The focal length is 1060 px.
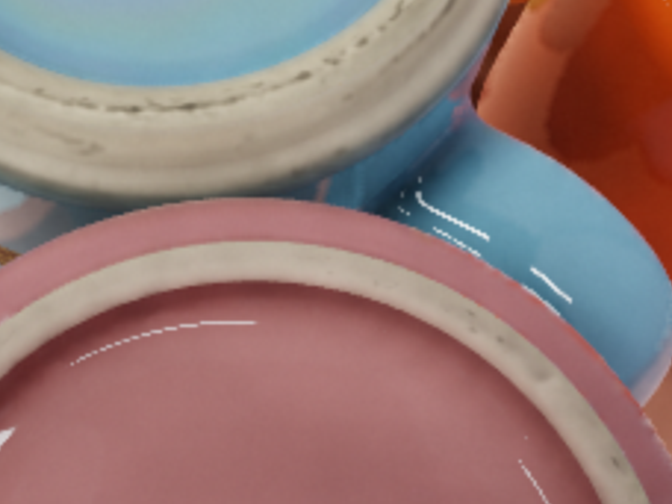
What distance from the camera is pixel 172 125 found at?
0.107 metres

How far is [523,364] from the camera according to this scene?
0.323ft

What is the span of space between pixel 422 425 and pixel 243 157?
33 millimetres

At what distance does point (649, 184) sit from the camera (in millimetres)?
177

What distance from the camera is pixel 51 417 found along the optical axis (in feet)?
0.315

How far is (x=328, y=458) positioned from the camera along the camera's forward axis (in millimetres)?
97

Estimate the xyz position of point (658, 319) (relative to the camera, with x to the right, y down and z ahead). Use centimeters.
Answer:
(3.8, 0.8, 13.4)

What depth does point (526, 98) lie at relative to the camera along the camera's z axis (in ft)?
0.666

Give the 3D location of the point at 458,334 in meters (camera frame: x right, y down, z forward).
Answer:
(0.011, 0.008, 0.099)

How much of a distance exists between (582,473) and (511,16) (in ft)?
0.563

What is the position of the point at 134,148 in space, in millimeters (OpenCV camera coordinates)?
(-21, -11, 108)

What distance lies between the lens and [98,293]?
0.097 m

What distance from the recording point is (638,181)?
0.588 ft

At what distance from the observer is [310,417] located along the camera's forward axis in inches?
3.88
